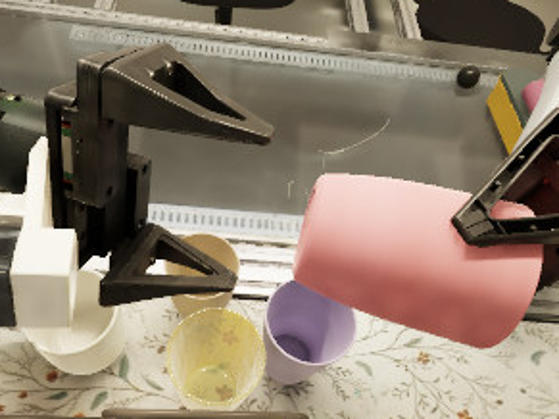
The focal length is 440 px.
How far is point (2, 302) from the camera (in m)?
0.162
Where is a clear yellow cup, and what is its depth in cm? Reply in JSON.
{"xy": [218, 339], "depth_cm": 44.4}
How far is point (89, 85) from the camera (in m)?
0.187
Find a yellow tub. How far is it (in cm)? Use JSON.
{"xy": [506, 123], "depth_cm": 74.5}
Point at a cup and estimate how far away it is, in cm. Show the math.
Pixel: (388, 241)
Opposite edges: (303, 219), (535, 290)
Size in the image = √((535 − 303)² + (290 − 219)²) = 243 px
Physical size ≈ 10.7 cm
Distance from the camera = focal length × physical size / size in the image = 440 × 10.7 / 243 = 19.4 cm
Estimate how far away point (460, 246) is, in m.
0.197
